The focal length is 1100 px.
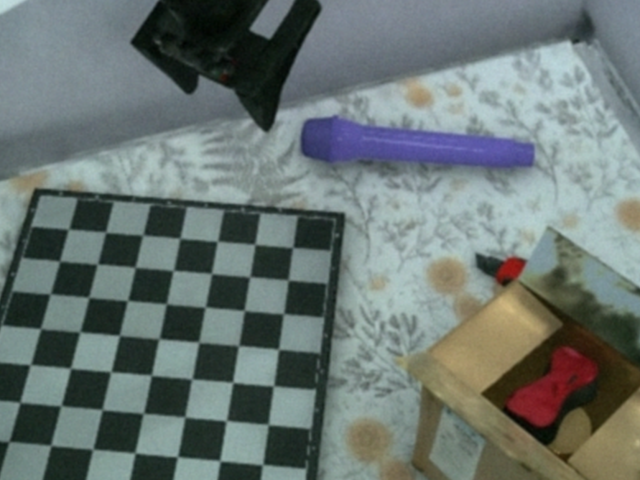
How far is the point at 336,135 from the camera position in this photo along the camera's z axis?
108.6cm

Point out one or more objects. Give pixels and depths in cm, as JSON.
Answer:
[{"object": "purple cylinder", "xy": [371, 142], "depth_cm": 109.3}]

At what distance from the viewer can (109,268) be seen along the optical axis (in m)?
1.03

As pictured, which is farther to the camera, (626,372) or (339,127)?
(339,127)

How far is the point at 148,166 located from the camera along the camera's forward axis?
1126 millimetres

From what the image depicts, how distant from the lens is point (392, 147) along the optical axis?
3.588ft

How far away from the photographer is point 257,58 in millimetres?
872

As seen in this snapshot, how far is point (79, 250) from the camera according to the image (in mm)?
1046

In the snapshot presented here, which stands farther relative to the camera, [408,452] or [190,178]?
[190,178]

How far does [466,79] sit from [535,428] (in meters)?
0.52

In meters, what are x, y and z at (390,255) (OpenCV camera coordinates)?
(0.068, 0.015, 1.065)

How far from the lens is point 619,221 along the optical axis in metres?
1.08

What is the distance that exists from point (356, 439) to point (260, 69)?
331mm

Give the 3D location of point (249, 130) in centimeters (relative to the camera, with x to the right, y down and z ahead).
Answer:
(-7.4, -11.4, 115.1)

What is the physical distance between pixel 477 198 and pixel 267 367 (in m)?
0.28

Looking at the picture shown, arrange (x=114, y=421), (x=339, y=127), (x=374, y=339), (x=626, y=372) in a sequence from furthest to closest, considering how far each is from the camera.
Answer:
(x=339, y=127) > (x=374, y=339) > (x=114, y=421) > (x=626, y=372)

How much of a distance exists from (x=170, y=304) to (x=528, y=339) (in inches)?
14.63

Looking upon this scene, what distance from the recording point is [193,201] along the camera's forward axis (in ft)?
3.53
